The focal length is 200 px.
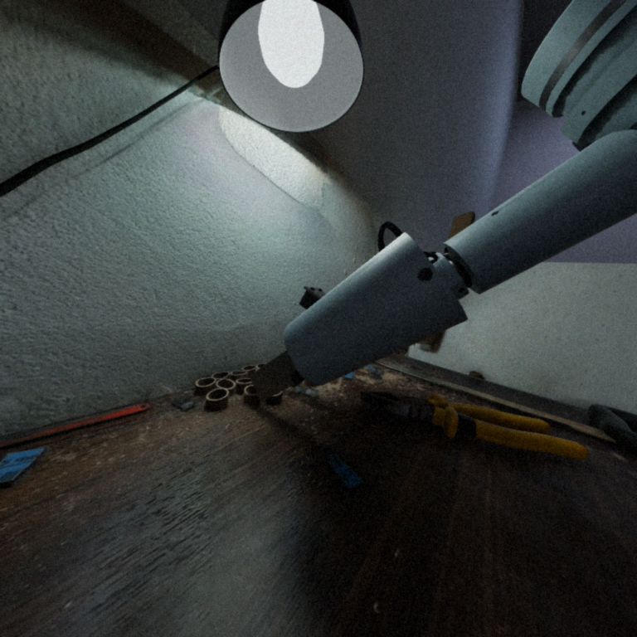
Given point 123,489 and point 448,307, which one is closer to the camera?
point 448,307

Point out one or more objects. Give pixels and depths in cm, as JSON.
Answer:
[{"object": "black lamp shade", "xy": [343, 6], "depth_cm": 13.3}, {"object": "yellow handled pliers", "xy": [473, 421], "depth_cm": 19.8}, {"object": "blue scrap", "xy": [8, 470], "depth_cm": 11.5}, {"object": "hacksaw blade", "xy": [127, 411], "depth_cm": 17.2}, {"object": "brown ring", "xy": [216, 396], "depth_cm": 20.6}]

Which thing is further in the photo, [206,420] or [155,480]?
[206,420]

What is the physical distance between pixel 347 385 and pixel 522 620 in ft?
0.68

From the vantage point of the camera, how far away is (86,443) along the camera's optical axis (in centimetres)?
14.1

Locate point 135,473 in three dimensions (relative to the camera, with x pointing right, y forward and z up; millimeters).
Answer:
(-117, 125, -99)

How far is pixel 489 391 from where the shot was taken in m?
0.34

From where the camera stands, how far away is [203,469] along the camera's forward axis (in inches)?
5.26

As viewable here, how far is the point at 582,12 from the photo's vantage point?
0.312ft

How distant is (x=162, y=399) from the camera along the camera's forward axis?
19.9cm

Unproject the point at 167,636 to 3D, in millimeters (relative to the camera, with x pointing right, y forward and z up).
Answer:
(-55, 71, -116)

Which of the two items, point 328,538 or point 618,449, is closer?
point 328,538

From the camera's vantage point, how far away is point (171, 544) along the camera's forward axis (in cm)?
9.5

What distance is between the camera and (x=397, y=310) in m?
0.08

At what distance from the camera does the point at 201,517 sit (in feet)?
0.35

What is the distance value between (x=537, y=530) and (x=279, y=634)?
164 mm

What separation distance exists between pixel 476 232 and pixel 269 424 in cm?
21.7

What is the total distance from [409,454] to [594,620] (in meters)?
0.10
